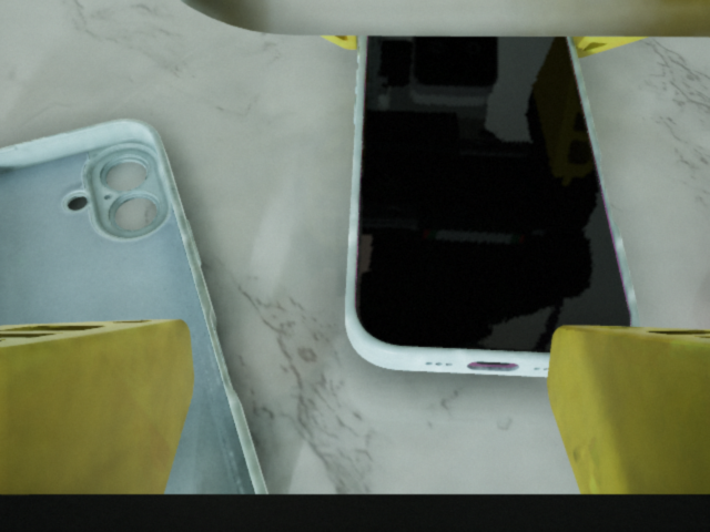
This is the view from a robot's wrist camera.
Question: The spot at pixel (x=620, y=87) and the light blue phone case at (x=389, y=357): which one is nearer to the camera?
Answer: Should be the light blue phone case at (x=389, y=357).

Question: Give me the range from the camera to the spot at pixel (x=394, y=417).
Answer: 16.1 cm.

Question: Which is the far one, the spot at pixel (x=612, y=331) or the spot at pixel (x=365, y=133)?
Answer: The spot at pixel (x=365, y=133) is the more distant one.

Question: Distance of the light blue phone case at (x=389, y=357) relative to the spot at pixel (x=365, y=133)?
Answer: Straight line: 7.3 cm.

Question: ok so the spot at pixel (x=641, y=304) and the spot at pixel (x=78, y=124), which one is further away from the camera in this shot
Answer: I think the spot at pixel (x=78, y=124).

